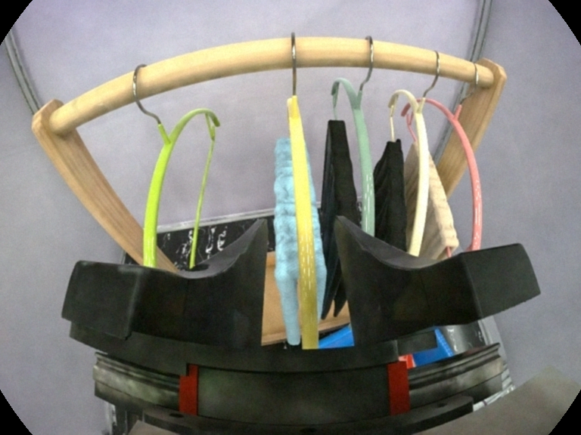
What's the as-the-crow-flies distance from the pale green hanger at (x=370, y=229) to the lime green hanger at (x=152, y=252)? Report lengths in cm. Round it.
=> They're about 18 cm apart.
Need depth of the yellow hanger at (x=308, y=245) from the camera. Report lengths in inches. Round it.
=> Its depth is about 6 in.
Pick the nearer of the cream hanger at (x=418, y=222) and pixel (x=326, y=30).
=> Pretty sure it's the cream hanger at (x=418, y=222).
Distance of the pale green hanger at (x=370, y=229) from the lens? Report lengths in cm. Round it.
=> I'd estimate 20 cm.
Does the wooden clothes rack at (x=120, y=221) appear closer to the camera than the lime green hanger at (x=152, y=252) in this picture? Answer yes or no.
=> No.
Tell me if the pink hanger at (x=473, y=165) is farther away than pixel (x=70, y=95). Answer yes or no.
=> No.
